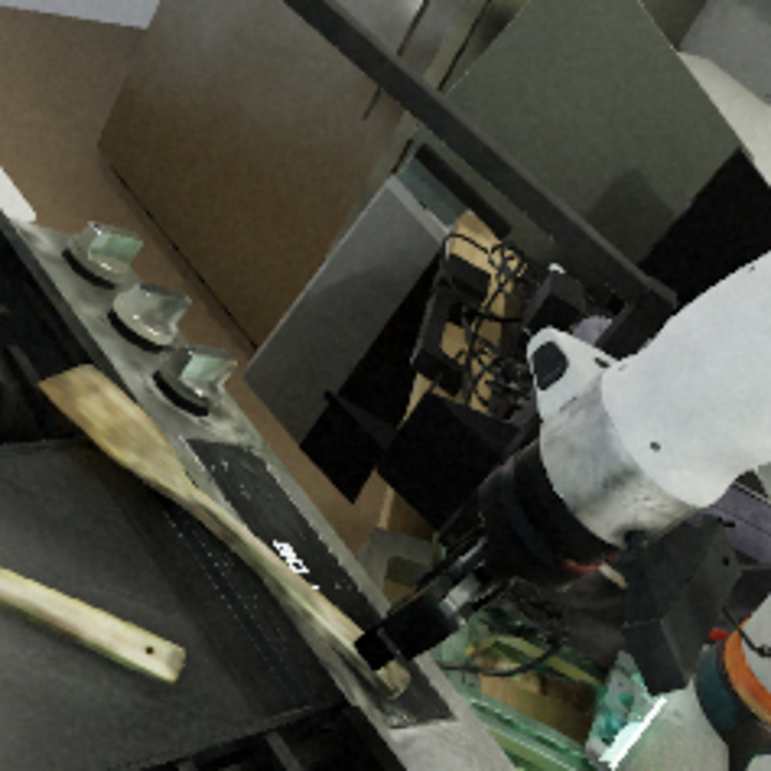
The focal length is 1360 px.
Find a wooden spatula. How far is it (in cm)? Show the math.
Location: (157, 457)
Edge pixels: (63, 374), (404, 689)
Size in the image = √((404 − 63)² + (689 − 374)²) = 464 px
Actual size ≈ 29.5 cm
Depth = focal length × actual size ÷ size in the image = 1360 × 29.5 ÷ 464 = 86.5 cm
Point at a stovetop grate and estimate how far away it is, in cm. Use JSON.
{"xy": [291, 762], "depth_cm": 72.0}
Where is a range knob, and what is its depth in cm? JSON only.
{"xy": [190, 362], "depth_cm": 98.4}
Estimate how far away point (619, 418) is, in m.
0.68
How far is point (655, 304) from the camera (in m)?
1.14
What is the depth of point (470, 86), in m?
1.95
